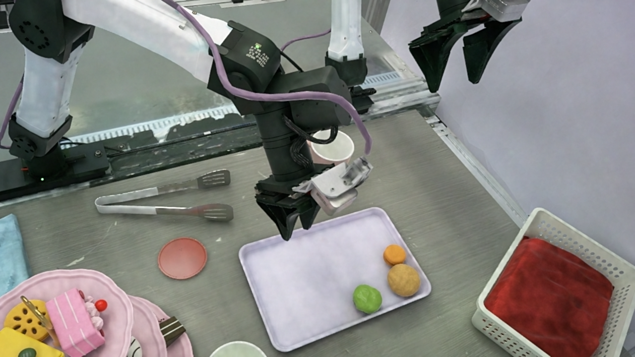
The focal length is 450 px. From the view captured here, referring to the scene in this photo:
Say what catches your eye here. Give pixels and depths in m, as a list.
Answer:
- tan round bun (396, 276): 0.793 m
- red round coaster (173, 262): 0.774 m
- white basket (619, 330): 0.751 m

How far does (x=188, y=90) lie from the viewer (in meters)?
1.05

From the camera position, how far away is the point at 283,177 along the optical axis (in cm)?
58.3

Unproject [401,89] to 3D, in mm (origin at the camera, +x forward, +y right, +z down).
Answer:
(1195, 224, -238)

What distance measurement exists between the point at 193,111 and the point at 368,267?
522mm

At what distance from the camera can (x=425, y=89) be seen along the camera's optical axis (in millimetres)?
1231

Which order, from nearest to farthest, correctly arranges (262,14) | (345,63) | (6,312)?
(6,312)
(345,63)
(262,14)

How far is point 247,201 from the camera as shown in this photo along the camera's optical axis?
884 mm

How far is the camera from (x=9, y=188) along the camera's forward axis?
2.583 feet

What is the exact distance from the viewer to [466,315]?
80.1cm

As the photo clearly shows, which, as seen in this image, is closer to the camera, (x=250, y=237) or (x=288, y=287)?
(x=288, y=287)

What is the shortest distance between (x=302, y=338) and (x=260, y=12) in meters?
0.97

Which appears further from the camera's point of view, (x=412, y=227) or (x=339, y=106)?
(x=412, y=227)

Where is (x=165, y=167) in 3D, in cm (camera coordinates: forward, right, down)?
(91.3, -30.9, -2.3)

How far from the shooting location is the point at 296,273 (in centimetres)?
79.8

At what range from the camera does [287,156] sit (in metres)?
0.57

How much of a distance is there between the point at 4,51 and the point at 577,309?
1316 mm

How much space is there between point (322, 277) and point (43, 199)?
0.53 metres
